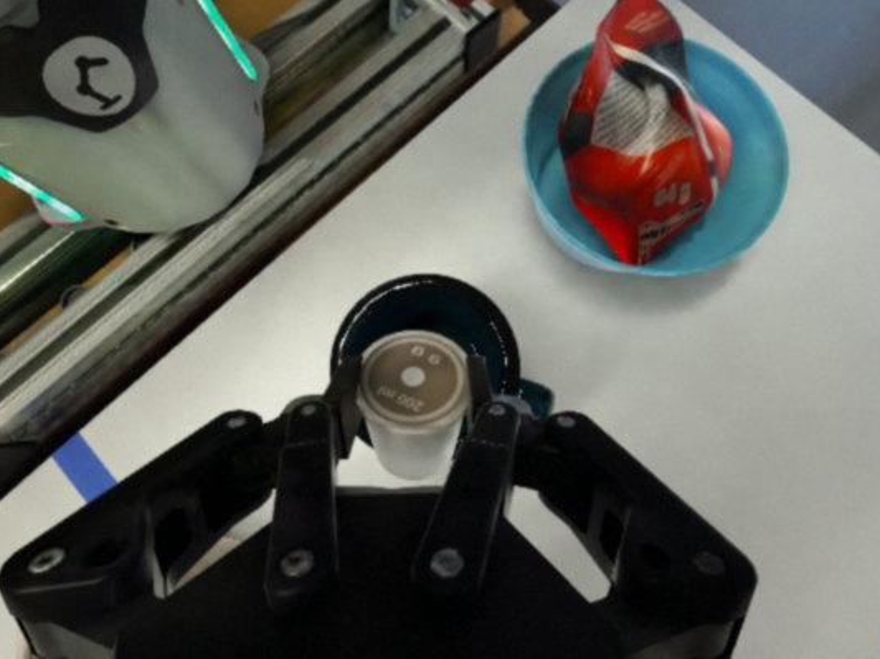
shift to point the gripper at the red snack bag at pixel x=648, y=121: right: 13 centimetres; up: 10 centimetres
